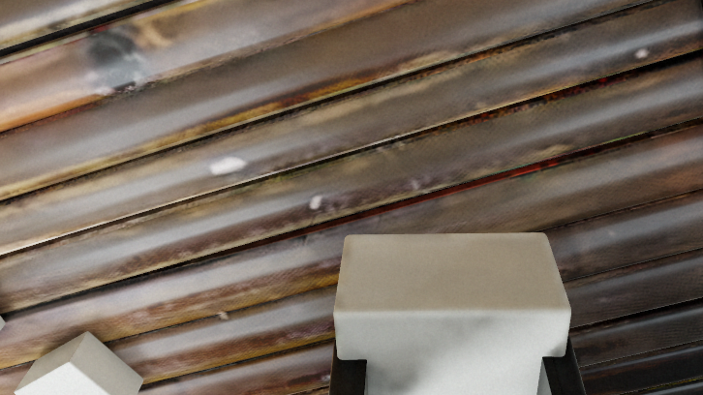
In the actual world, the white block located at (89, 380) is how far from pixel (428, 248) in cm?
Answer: 30.5cm
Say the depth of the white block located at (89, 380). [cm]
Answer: 37.3cm
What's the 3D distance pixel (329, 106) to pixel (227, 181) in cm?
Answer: 6.9cm
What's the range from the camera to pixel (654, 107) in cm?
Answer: 29.5cm
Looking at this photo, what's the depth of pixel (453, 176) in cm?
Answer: 32.2cm
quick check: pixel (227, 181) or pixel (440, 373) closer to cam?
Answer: pixel (440, 373)
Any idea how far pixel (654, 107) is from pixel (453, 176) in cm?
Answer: 10.4cm
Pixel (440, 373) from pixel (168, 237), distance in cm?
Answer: 25.4cm
